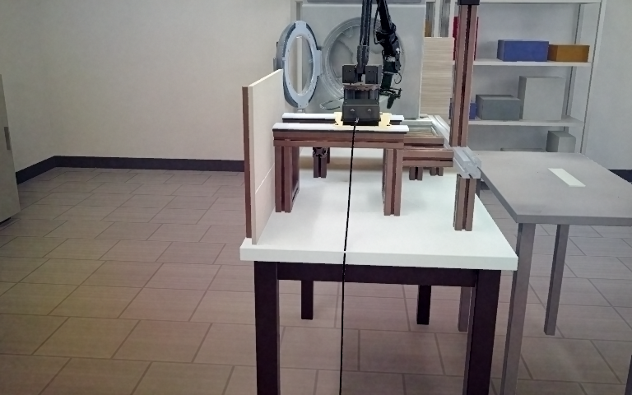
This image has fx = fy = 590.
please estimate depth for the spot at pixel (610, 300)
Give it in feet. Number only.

8.8

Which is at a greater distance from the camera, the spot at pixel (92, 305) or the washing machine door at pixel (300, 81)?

spot at pixel (92, 305)

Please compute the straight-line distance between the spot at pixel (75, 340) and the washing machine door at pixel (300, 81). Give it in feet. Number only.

4.6

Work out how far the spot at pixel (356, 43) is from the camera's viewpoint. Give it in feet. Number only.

6.3

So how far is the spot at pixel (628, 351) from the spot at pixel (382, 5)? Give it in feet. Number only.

5.4

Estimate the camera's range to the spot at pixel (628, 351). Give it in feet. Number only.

7.4

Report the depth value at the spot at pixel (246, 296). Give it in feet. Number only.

8.8

